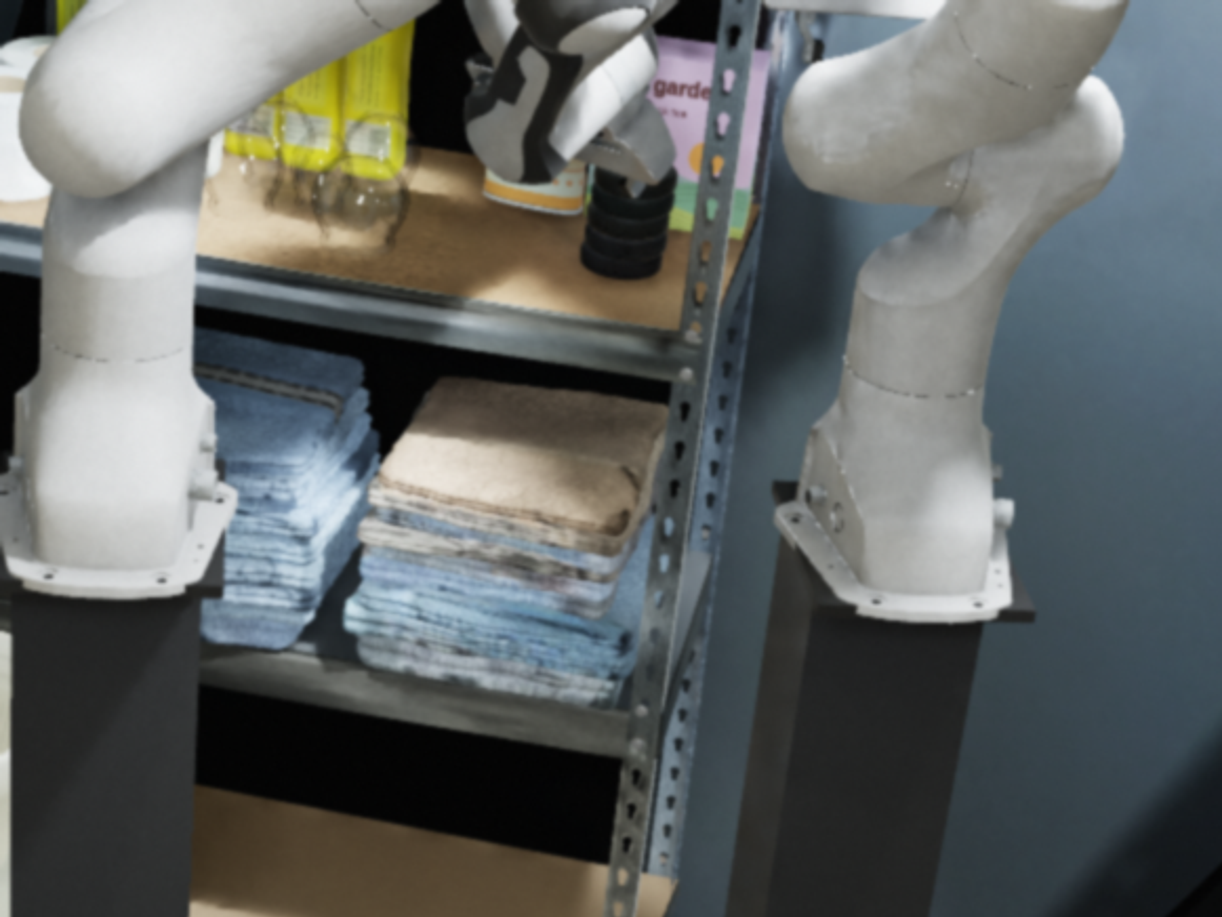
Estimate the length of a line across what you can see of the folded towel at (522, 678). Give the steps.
True size: about 26.1 cm
Edge pixels: (357, 649), (618, 696)
Size in the image = sqrt((618 - 357)^2 + (696 - 649)^2) = 265 px
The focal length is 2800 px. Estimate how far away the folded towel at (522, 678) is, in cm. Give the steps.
Distance from the camera = focal length * true size / size in the image = 2800 * 26.1 / 265 = 275.8 cm
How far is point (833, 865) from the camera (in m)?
2.307
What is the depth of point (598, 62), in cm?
218.1
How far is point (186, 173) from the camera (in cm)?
203.1
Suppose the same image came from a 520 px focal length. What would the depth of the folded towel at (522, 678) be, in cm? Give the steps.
Distance from the camera = focal length * true size / size in the image = 520 * 26.1 / 265 = 51.2 cm
